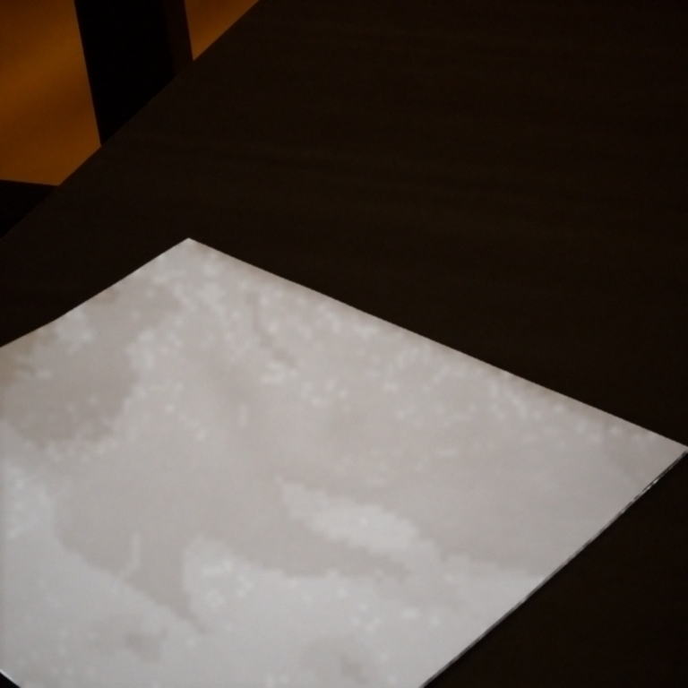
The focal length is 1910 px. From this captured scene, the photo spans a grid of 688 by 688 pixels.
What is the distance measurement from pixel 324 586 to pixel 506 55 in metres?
0.292

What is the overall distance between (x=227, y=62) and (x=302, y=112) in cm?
5.3

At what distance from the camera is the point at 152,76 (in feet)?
5.662

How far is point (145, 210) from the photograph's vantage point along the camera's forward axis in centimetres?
61.1

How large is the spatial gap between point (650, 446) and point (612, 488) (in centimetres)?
2.0

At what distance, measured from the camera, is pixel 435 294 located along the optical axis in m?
0.554

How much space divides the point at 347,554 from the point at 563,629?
0.057 meters

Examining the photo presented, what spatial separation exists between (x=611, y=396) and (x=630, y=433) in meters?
0.020

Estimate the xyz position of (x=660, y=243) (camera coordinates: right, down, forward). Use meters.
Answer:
(0.094, -0.030, 0.567)

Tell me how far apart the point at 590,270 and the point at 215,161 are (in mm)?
144

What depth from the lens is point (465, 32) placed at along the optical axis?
2.303 feet

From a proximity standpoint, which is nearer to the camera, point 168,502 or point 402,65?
point 168,502

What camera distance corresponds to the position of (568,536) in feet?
1.496

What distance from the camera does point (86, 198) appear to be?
2.037ft

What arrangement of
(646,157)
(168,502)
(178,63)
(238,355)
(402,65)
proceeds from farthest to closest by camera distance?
(178,63) → (402,65) → (646,157) → (238,355) → (168,502)

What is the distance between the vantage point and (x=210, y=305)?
0.555m

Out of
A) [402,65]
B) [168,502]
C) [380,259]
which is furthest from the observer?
[402,65]

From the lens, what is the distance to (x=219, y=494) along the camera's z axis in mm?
480

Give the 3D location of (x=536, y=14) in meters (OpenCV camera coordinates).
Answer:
(0.072, -0.123, 0.710)

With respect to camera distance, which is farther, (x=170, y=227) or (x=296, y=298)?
(x=170, y=227)

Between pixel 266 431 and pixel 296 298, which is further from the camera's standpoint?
pixel 296 298

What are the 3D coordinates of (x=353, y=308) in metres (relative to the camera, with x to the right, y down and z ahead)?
(0.003, -0.010, 0.548)

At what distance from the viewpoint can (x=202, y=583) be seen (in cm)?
45.2
